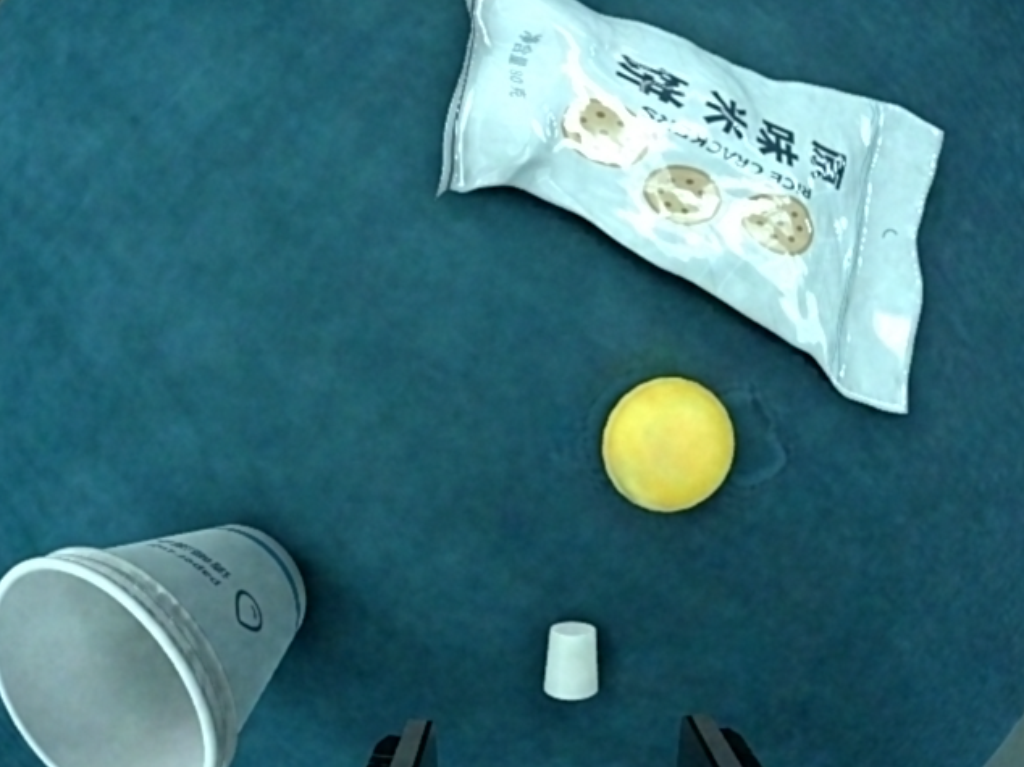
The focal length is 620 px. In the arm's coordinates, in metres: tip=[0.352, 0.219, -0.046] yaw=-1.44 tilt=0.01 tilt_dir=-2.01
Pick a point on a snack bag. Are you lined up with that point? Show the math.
Snack bag: at (819, 209)
Spot straight below the gripper: (549, 667)
Offset right in the image: about 0.094 m
Offset up in the image: about 0.160 m
Image right, in the arm's axes = (cos(yaw), sin(yaw)) = (cos(-1.44), sin(-1.44)) = (0.130, -0.991)
Image up, in the arm's axes = (-sin(yaw), cos(yaw)) = (0.991, 0.130)
Move = offset right * image right + offset up * image up = 0.094 * (0.130, -0.991) + 0.160 * (0.991, 0.130) = (0.171, -0.072) m
New position = tip + move = (0.352, 0.219) + (0.171, -0.072) = (0.523, 0.147) m
Distance to move = sqrt(0.171^2 + (-0.072)^2) = 0.186 m
Lined up (within 0.02 m)? 0.186 >= 0.02, so no
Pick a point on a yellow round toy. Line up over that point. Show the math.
Yellow round toy: at (669, 425)
Spot straight below the gripper: (549, 667)
Offset right in the image: about 0.038 m
Offset up in the image: about 0.087 m
Image right, in the arm's axes = (cos(yaw), sin(yaw)) = (cos(-1.44), sin(-1.44)) = (0.130, -0.991)
Image up, in the arm's axes = (-sin(yaw), cos(yaw)) = (0.991, 0.130)
Move = offset right * image right + offset up * image up = 0.038 * (0.130, -0.991) + 0.087 * (0.991, 0.130) = (0.091, -0.026) m
New position = tip + move = (0.352, 0.219) + (0.091, -0.026) = (0.443, 0.193) m
Distance to move = sqrt(0.091^2 + (-0.026)^2) = 0.095 m
Lined up before moving (within 0.02 m)? 0.095 >= 0.02, so no
